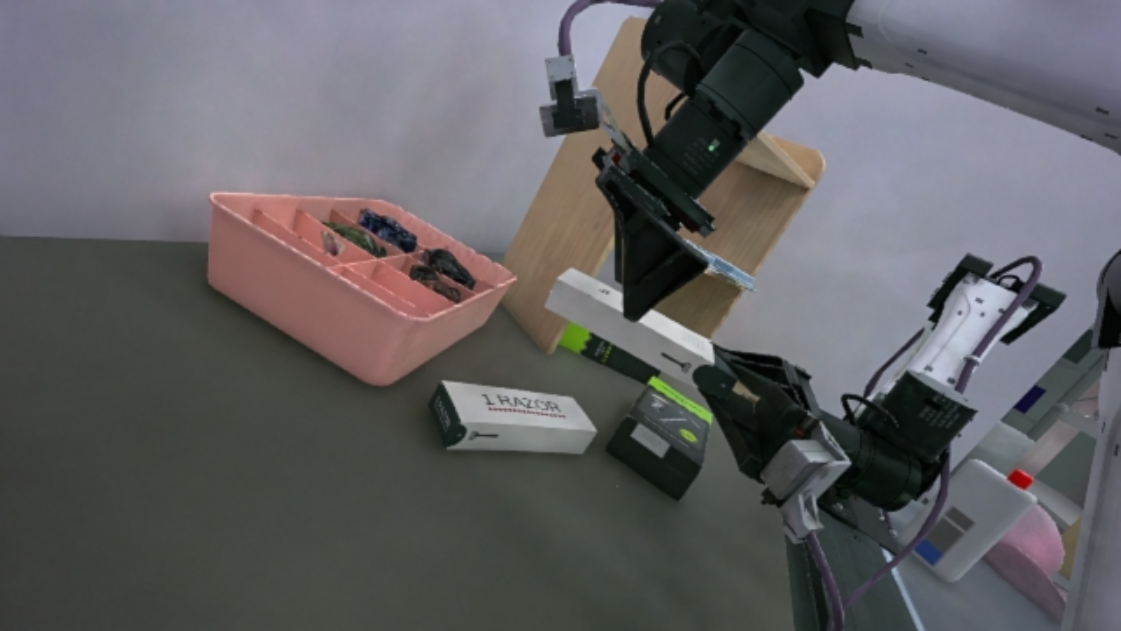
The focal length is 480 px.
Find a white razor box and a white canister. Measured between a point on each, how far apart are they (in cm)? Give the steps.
White razor box: at (472, 409), depth: about 42.9 cm
White canister: at (967, 507), depth: about 68.1 cm
Difference in the image plane: about 68.8 cm
Depth difference = 68.1 - 42.9 = 25.2 cm
Distance = sqrt(difference in the image plane^2 + depth difference^2) = sqrt(68.8^2 + 25.2^2) = 73.3 cm
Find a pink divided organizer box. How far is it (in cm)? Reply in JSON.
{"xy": [412, 323], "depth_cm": 41.7}
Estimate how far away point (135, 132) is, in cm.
42.3
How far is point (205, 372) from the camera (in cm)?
36.3
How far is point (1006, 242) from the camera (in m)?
0.910
